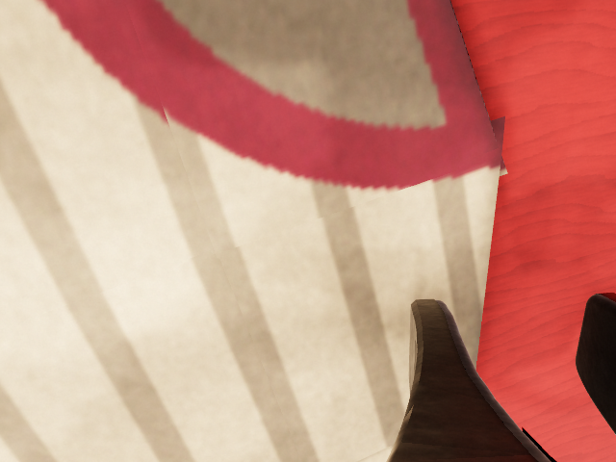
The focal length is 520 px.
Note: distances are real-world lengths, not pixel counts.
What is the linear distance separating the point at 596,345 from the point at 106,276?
0.10 meters

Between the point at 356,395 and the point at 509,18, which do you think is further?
the point at 356,395

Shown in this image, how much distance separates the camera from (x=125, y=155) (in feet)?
0.31

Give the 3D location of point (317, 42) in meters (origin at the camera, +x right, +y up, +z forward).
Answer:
(0.002, 0.035, 0.097)

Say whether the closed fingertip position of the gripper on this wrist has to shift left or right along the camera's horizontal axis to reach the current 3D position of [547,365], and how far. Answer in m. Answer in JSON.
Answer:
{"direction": "right", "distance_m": 0.025}

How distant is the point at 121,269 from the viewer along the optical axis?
4.08 inches

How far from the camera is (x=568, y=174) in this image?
130mm

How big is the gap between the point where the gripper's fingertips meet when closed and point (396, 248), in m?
0.03

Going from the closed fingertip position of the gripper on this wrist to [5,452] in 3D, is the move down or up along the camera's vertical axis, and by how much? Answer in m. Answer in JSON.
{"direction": "down", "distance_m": 0.025}

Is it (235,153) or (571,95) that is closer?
(235,153)

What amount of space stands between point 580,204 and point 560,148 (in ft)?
0.06

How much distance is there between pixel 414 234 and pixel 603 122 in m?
0.06

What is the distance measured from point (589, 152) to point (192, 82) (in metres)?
0.10

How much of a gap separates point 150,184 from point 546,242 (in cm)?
10.1

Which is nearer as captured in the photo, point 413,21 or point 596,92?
point 413,21

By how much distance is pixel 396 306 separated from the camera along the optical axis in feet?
0.41

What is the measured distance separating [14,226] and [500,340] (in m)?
0.12

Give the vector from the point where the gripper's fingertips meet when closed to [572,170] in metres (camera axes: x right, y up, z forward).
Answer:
(0.019, 0.038, 0.009)

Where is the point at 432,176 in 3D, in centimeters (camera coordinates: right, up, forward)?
(2.8, 1.2, 11.4)

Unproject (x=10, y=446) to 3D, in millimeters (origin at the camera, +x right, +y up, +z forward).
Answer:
(-64, -46, 111)

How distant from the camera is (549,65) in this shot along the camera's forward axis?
116mm

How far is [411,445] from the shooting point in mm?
65

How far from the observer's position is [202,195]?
0.336 feet

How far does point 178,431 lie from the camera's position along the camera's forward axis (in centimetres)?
12.3

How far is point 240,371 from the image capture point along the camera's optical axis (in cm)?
12.1
